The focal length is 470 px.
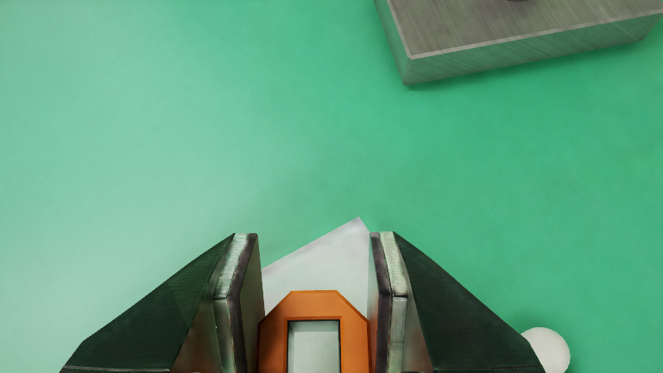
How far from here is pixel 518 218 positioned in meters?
0.160

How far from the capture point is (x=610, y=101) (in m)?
0.180

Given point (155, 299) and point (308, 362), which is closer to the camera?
point (155, 299)

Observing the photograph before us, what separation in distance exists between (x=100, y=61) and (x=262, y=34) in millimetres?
66

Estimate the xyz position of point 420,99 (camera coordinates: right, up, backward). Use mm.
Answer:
(34, 33, -181)

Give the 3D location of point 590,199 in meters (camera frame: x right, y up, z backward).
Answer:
(0.089, -0.005, -0.163)

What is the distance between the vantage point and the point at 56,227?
161 millimetres

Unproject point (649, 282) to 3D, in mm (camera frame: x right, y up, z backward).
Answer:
(101, -31, -150)

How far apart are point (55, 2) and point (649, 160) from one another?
0.246 meters

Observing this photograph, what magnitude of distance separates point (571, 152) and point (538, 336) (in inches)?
2.86

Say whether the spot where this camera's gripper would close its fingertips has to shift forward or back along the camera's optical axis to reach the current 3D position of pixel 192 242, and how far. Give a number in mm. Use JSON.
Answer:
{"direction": "forward", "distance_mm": 49}

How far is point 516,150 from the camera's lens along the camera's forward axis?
0.562 feet

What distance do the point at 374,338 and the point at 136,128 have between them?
128 mm

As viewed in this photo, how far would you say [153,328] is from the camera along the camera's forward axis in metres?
0.074

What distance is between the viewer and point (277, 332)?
3.92 inches

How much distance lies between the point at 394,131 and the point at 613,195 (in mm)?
78

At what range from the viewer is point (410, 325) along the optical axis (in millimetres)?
83

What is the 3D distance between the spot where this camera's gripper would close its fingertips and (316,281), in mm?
44

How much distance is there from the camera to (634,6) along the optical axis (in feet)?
0.576

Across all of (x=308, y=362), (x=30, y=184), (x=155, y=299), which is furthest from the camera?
(x=30, y=184)

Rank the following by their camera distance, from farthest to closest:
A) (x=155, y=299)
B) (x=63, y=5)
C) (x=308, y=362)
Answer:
(x=63, y=5) > (x=308, y=362) > (x=155, y=299)

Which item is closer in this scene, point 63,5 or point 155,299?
point 155,299

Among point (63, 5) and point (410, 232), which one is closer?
point (410, 232)

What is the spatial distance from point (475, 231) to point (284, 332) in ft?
0.275

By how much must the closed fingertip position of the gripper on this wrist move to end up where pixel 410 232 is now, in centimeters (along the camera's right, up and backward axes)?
(3.0, 0.7, -5.0)

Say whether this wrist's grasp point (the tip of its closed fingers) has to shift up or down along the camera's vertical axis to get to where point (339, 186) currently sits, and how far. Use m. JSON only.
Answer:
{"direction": "up", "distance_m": 0.023}

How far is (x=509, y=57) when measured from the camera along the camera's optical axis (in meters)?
0.179
